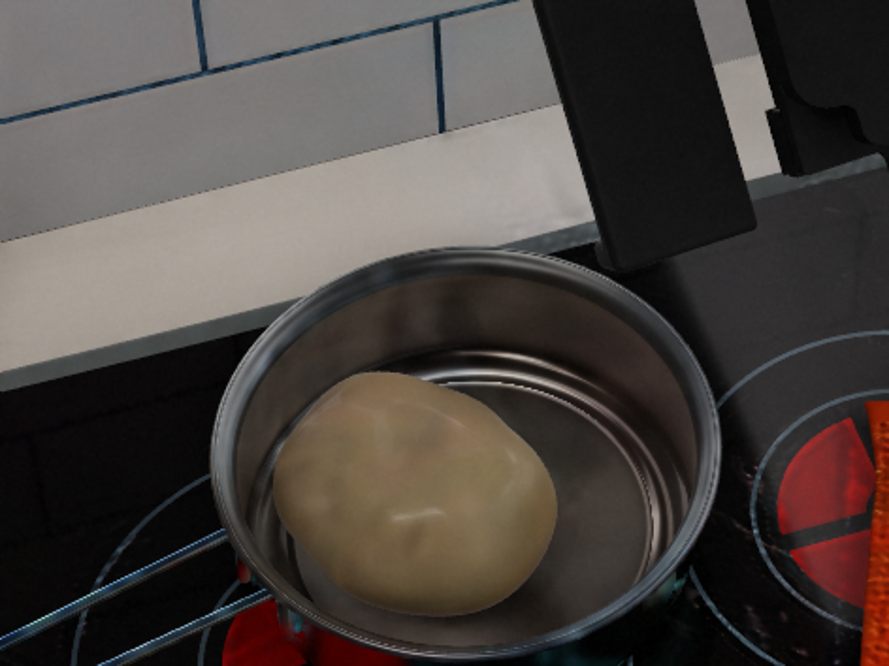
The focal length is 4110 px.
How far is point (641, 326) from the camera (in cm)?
80.7
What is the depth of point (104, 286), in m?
0.856
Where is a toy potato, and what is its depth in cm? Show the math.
Pixel: (400, 484)
Edges: (314, 404), (514, 591)
Size in pixels = √((514 − 314)² + (591 − 404)²) = 274 px
True size ≈ 5.2 cm
Distance from the camera = focal length × true size / size in pixels = 4110 × 5.2 / 274 = 78.0 cm
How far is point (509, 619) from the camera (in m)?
0.797
